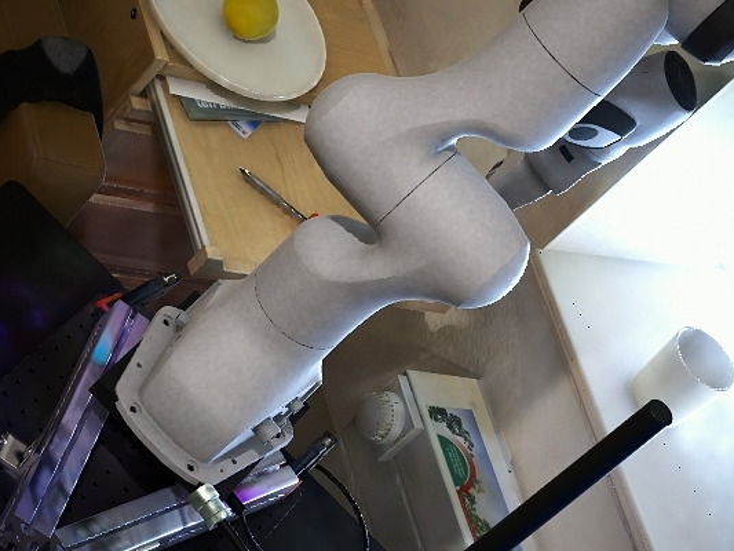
[INFO] the white mug at pixel [679, 380] range from camera: 10.4 feet
[INFO] dist the white mug at pixel [679, 380] to the grey-green flat rectangle at pixel [198, 113]: 2.2 feet
[INFO] depth at the red screwdriver at pixel [291, 208]: 10.4 feet
[INFO] distance camera to the grey-green flat rectangle at pixel [198, 113]: 10.4 feet
